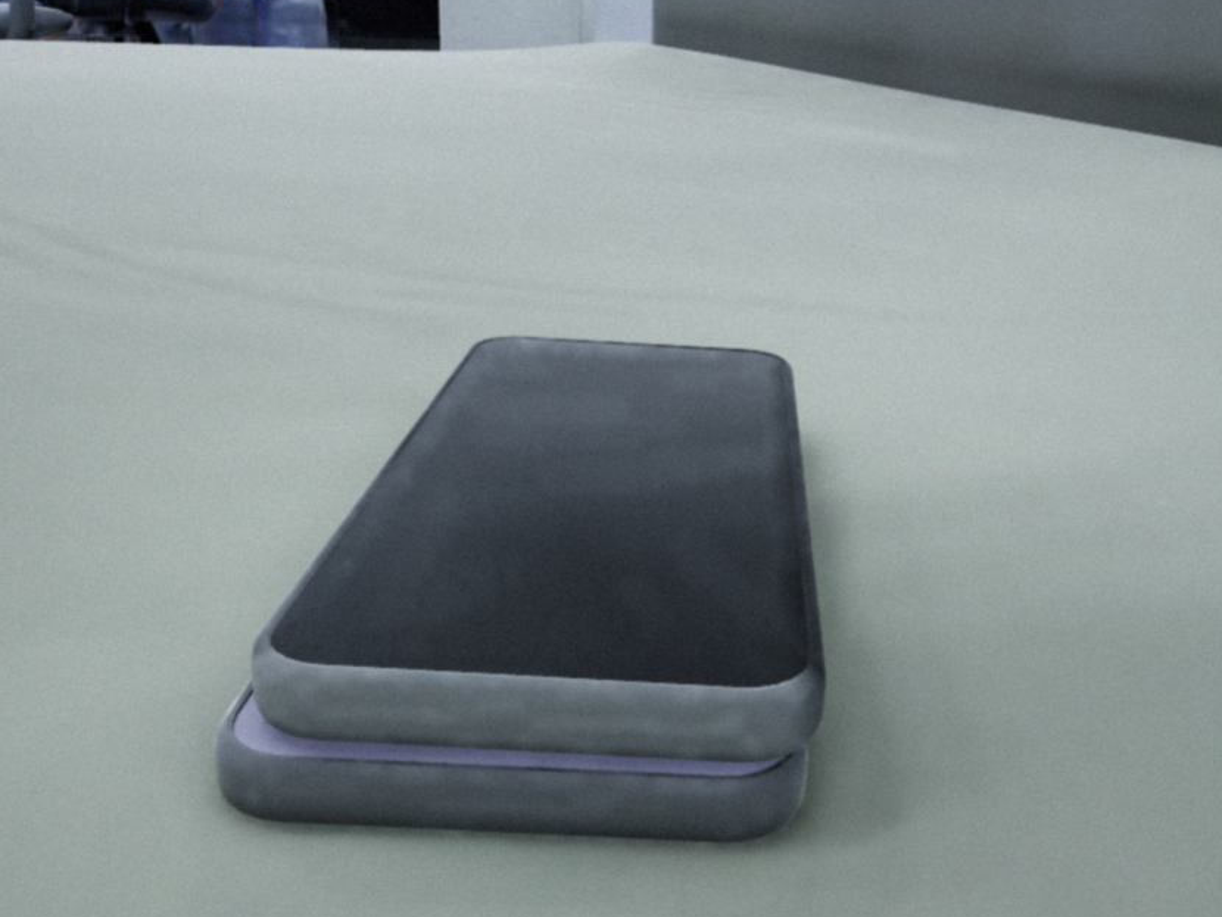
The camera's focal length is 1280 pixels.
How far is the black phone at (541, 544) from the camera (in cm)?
19.7
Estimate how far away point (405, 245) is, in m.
0.488
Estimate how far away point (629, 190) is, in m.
0.640
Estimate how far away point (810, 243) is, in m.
0.536
